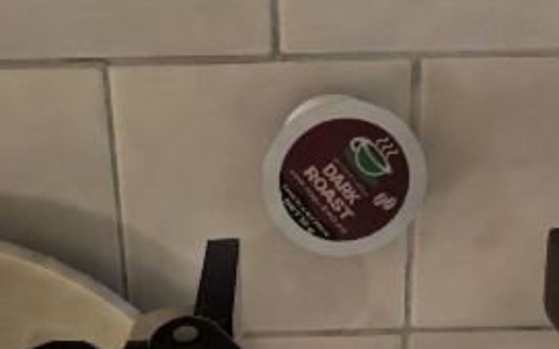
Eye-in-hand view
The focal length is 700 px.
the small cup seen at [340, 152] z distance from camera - 21 centimeters
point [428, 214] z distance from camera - 27 centimeters
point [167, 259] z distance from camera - 27 centimeters
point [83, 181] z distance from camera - 26 centimeters
